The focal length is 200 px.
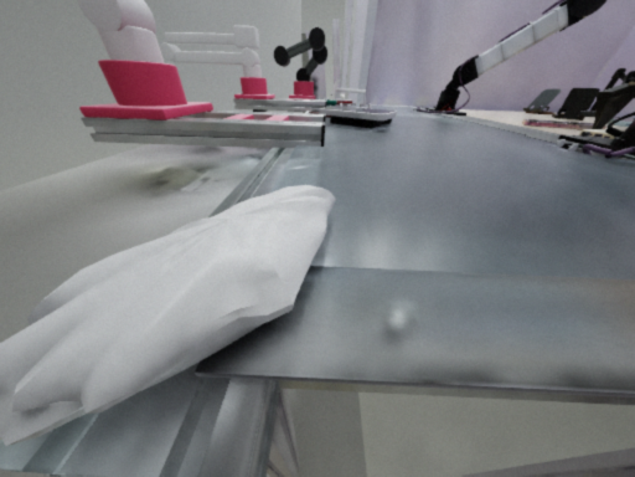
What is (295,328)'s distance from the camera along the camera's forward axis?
66 mm

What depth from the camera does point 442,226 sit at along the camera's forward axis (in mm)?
118

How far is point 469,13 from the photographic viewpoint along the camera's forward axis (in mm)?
823

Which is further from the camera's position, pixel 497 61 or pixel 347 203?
pixel 497 61

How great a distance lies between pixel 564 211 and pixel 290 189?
18.6cm

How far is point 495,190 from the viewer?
163 millimetres

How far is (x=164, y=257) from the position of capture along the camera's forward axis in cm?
5.1

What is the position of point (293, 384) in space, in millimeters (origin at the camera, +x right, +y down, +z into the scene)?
(-9, 55, 76)

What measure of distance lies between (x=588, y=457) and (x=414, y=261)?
0.52 metres

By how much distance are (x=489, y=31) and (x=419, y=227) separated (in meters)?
1.32

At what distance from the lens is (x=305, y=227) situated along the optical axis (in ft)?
0.25

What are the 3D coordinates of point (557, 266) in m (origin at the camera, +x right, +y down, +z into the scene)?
(0.111, 0.013, 0.093)

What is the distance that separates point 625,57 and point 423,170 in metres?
1.51

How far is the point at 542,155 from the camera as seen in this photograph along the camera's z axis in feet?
0.85

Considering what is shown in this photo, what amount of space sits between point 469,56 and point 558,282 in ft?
4.26

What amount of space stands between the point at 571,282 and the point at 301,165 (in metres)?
0.19

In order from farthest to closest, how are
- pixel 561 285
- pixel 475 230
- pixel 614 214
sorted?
1. pixel 614 214
2. pixel 475 230
3. pixel 561 285

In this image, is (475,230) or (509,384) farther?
(475,230)

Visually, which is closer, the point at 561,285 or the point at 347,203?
the point at 561,285

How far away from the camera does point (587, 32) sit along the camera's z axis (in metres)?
0.84

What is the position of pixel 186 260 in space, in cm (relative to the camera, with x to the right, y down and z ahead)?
(-3.4, 0.6, 5.2)

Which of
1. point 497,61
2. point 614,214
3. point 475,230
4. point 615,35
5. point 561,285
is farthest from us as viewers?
point 615,35

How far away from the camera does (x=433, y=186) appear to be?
166 millimetres
